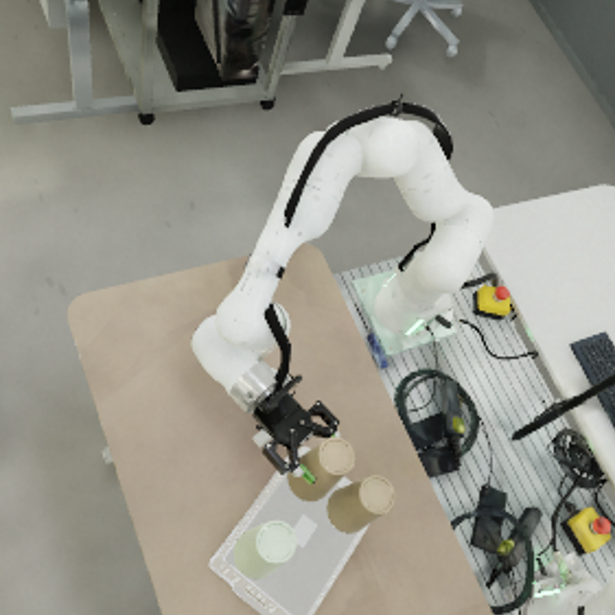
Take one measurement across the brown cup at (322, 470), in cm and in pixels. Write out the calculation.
Physical size ≈ 8.0 cm
Edge pixels: (305, 453), (336, 484)
Size in the image = sqrt((336 - 305)^2 + (484 - 453)^2) = 44 px
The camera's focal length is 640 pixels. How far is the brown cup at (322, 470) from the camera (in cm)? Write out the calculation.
Distance = focal length * physical size / size in the image = 640 * 8.0 / 44 = 116.4 cm
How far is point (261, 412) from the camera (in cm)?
112.5
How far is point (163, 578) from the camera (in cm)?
115.5
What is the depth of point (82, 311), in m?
1.32
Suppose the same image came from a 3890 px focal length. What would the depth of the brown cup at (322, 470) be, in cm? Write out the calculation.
Distance = focal length * physical size / size in the image = 3890 * 8.0 / 44 = 707.3 cm
